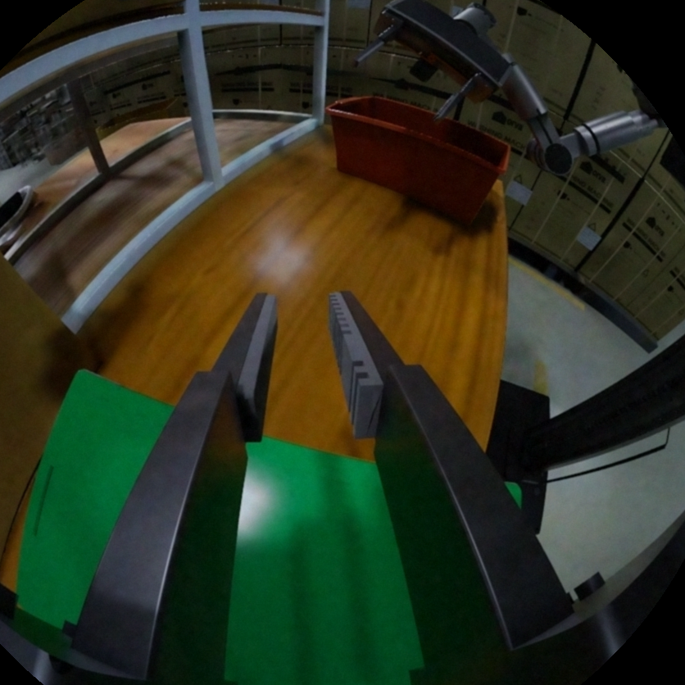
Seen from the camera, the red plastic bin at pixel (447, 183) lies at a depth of 42.5 cm.
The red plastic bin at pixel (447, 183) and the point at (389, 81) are 156.6 cm apart.
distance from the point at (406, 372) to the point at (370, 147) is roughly 53.1 cm
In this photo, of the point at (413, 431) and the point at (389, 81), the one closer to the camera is the point at (413, 431).
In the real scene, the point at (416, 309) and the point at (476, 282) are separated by 12.5 cm, point to point.
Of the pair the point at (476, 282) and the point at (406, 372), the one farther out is the point at (476, 282).
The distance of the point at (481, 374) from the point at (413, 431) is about 32.7 cm.
